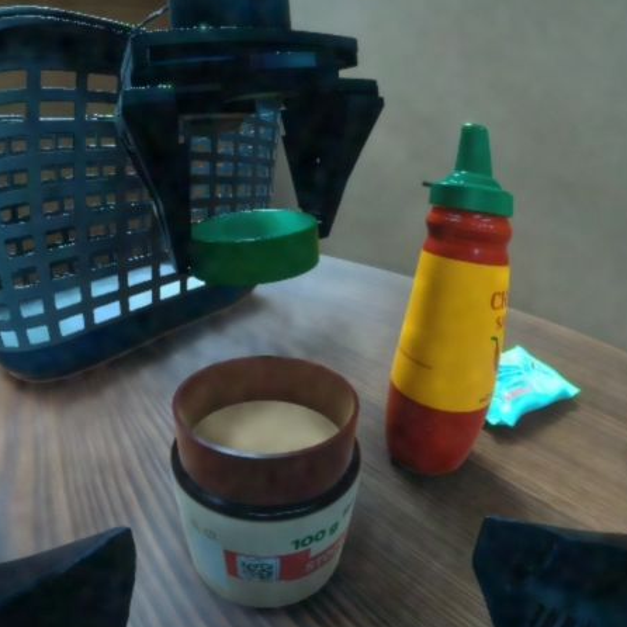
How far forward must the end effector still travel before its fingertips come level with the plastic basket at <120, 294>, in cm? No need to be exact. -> 23 cm
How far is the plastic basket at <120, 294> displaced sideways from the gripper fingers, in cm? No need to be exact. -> 13 cm to the left
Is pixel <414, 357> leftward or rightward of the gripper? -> right
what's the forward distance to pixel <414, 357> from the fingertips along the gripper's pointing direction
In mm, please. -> 105 mm
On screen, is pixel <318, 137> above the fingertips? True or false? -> true
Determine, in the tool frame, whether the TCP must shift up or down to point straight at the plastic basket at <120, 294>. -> up
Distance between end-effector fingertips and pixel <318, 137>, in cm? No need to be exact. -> 17 cm
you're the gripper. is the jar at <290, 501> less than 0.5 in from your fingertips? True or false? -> false
